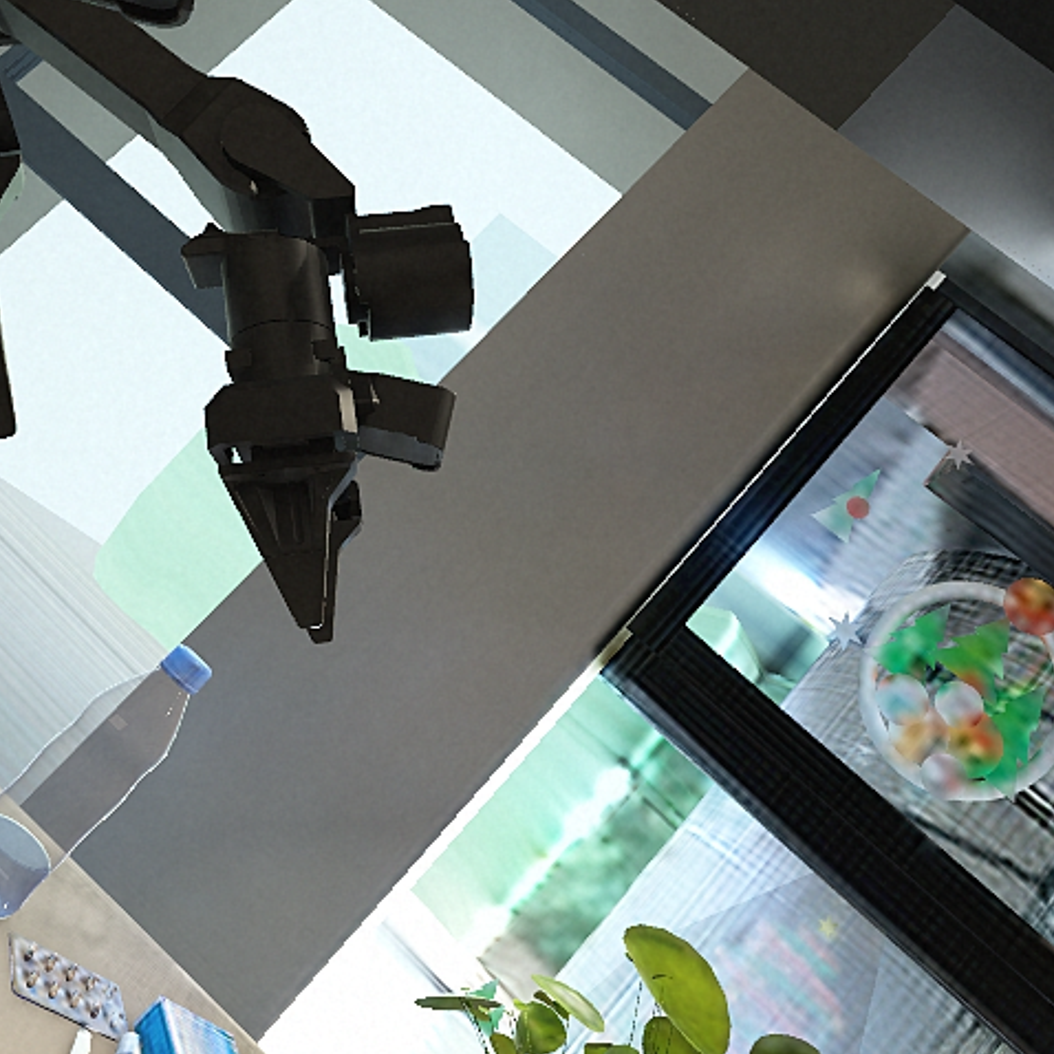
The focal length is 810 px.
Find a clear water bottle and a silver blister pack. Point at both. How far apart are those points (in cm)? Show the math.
Clear water bottle: at (1, 861), depth ≈ 52.8 cm
Silver blister pack: at (95, 1004), depth ≈ 54.7 cm
Gap in the image plane ≈ 11.6 cm
Depth gap = 54.7 − 52.8 = 1.9 cm
Total distance = √(gap in the image plane² + depth gap²) = √(11.6² + 1.9²) = 11.8 cm
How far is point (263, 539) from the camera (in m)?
0.357
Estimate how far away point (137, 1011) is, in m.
0.594
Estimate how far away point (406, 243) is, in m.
0.418
